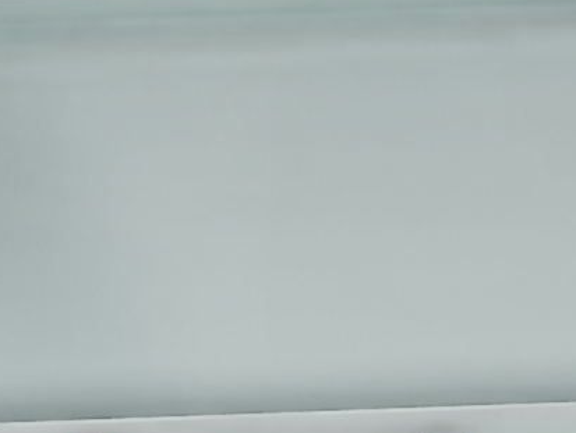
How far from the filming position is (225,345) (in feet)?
0.610

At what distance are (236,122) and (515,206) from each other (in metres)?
0.033

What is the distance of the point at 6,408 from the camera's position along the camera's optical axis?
0.183 metres

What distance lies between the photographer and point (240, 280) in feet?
0.616

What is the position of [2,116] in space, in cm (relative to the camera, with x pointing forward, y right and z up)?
(19.1, -3.3, 1.2)

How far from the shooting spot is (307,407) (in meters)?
0.183

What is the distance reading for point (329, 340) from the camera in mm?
187

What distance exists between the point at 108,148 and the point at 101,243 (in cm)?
1.1

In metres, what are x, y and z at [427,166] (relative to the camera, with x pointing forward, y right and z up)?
(0.191, 0.016, 0.006)

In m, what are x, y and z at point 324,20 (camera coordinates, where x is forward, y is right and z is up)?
(0.192, 0.004, 0.022)

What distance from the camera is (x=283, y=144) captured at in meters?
0.191

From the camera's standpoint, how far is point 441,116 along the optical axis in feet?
0.633

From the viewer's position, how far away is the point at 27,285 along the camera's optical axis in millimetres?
187

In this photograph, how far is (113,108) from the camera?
0.628 ft
